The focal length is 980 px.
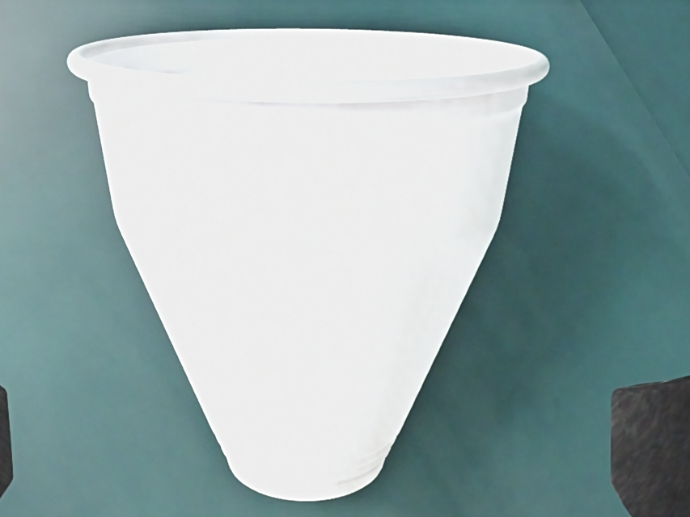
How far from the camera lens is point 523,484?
0.692 feet

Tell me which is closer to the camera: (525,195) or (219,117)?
(219,117)

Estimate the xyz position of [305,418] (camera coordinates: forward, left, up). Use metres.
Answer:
(0.164, 0.007, -0.027)

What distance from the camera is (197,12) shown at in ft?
0.68

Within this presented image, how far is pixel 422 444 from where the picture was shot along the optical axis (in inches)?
8.26

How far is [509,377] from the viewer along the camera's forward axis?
21.0 cm

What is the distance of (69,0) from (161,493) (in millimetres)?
106

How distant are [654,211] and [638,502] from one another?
11.5 cm

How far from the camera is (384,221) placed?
143 mm

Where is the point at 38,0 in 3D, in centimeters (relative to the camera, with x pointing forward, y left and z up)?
(20.5, 6.4, 5.4)

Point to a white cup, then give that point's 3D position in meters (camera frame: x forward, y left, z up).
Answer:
(284,237), at (0.142, 0.009, 0.003)

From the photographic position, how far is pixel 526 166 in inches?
8.22

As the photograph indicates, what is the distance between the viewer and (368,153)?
0.14 metres

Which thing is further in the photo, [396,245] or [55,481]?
[55,481]

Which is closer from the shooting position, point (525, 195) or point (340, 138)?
point (340, 138)

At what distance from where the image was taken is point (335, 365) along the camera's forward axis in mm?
157

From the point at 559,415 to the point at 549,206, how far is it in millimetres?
45
